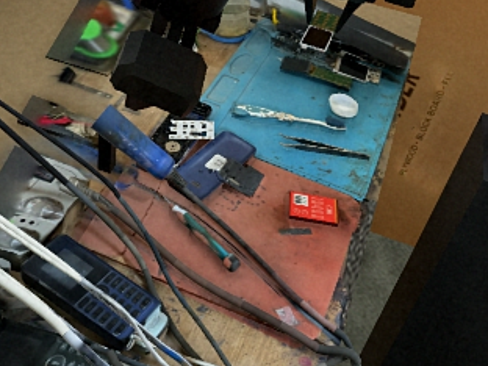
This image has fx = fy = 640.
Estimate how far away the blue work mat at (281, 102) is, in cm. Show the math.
Real size ≈ 23.2 cm
Endpoints: (214, 79), (386, 138)
Apparent size = √((386 − 214)² + (138 − 79)²) = 182 px
Distance = focal length × real size ÷ apparent size = 640 × 23.2 ÷ 182 = 81.6 cm
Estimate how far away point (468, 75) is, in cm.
138.2
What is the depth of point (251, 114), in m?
0.786
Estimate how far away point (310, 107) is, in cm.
82.5
